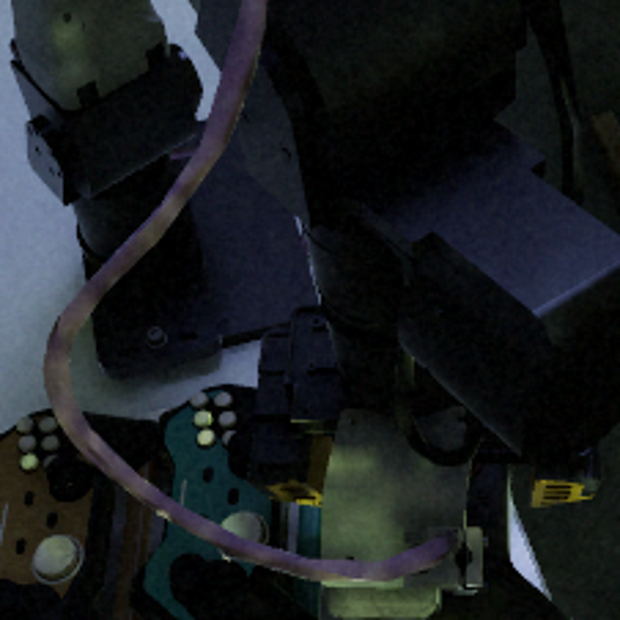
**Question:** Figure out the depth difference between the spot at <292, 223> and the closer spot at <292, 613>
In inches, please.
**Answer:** About 7.4 in

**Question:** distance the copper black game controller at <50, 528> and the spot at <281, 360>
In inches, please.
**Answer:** About 5.9 in

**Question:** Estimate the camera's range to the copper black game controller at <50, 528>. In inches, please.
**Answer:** About 22.3 in

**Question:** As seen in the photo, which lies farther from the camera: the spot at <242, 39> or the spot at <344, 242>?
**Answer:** The spot at <344, 242>

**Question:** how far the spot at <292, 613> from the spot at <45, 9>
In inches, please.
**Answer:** About 11.6 in

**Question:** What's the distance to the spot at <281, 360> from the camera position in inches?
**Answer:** About 20.2 in

